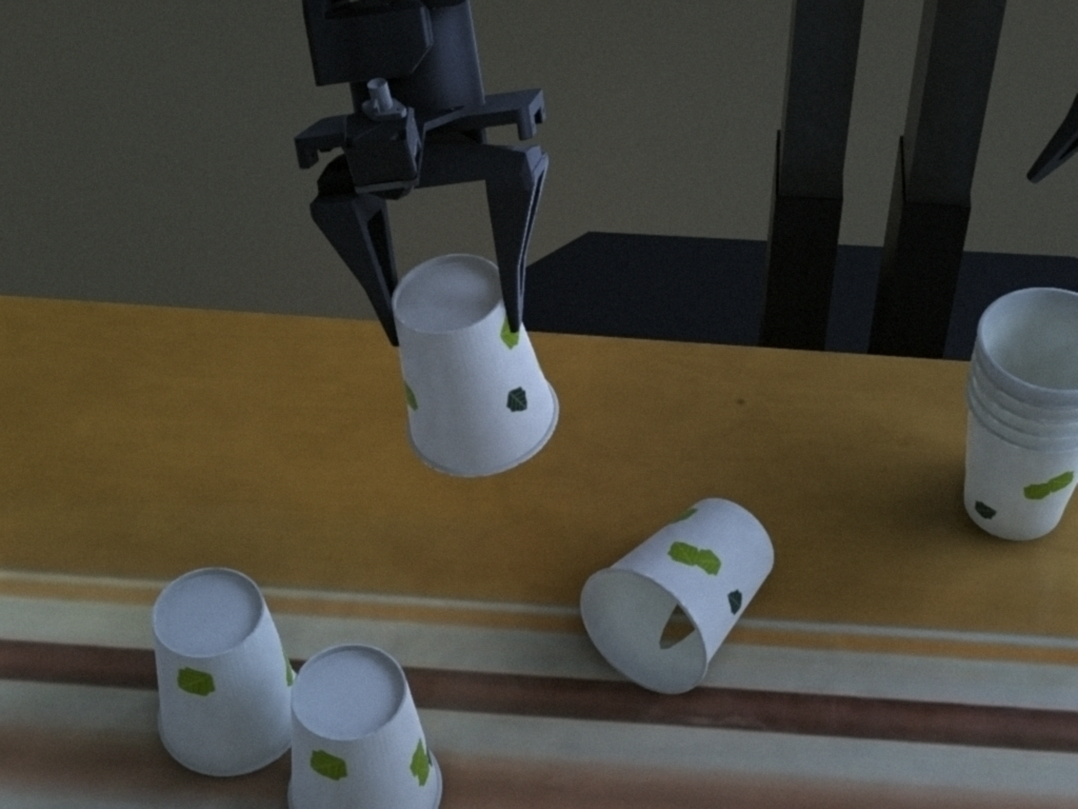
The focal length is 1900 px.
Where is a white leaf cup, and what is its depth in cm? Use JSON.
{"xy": [698, 568], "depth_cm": 91.8}
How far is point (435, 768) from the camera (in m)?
0.911
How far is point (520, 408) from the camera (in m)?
0.869
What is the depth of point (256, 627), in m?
0.871
